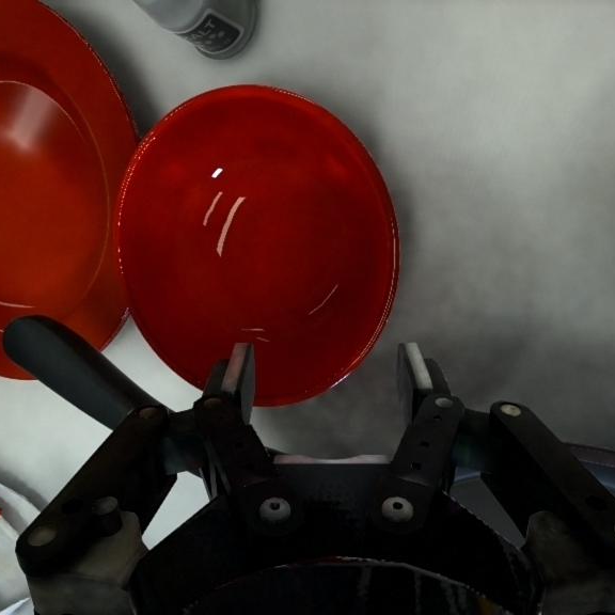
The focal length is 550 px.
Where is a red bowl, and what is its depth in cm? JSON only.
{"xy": [302, 224], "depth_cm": 31.7}
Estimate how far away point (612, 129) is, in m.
0.256
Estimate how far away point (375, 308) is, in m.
0.270
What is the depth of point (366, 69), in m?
0.293
